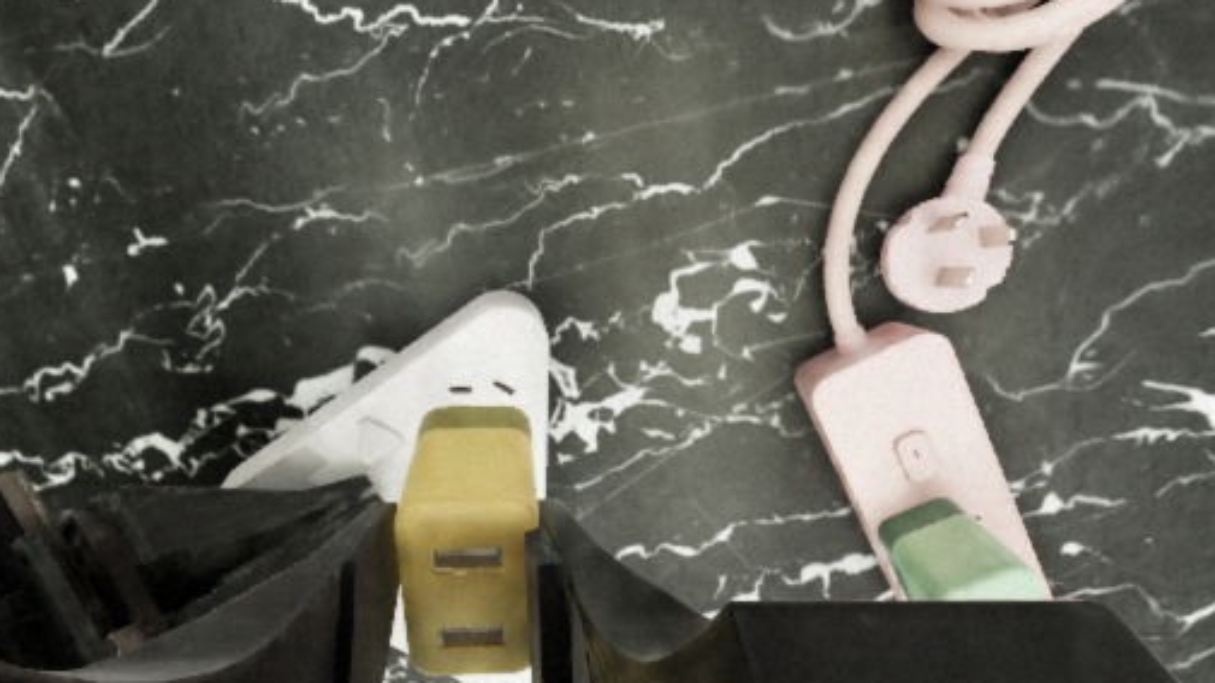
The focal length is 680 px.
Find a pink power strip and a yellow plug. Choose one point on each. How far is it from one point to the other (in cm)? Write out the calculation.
Pink power strip: pixel (862, 388), depth ≈ 21.5 cm
Yellow plug: pixel (482, 467), depth ≈ 13.1 cm
Difference across the image ≈ 11.7 cm
Depth difference = 21.5 - 13.1 = 8.4 cm
Total distance = √(difference across the image² + depth difference²) = √(11.7² + 8.4²) = 14.4 cm
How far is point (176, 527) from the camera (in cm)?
16.9
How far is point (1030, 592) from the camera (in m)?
0.18
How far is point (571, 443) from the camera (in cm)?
26.0
